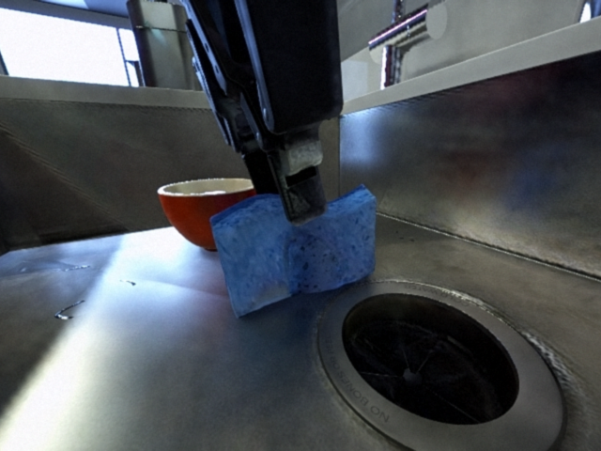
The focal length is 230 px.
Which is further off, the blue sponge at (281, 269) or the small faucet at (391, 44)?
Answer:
The small faucet, it's more distant.
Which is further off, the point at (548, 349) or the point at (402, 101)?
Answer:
The point at (402, 101), it's more distant.
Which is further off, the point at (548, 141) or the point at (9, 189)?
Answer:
The point at (9, 189), it's more distant.
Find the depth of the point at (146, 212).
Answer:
Maybe 0.300 m.
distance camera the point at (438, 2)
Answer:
0.244 m or so.
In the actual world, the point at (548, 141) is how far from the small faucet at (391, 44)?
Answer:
~0.228 m
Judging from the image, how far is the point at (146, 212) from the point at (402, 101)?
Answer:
Looks like 0.341 m.
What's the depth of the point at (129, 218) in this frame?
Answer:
Depth: 0.295 m.
